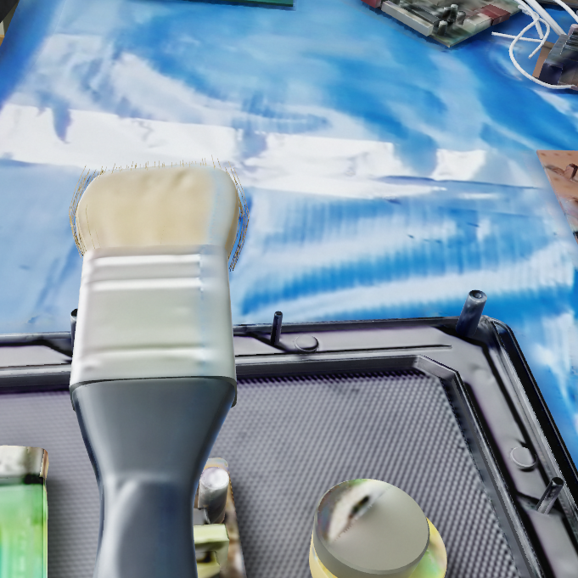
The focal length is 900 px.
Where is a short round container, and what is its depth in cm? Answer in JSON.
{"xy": [370, 551], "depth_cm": 25.0}
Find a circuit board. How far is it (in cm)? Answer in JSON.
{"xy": [443, 11], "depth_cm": 52.8}
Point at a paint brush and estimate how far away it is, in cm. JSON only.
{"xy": [135, 337], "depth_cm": 14.9}
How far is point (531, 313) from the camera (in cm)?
36.0
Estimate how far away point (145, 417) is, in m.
0.14
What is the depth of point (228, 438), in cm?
30.8
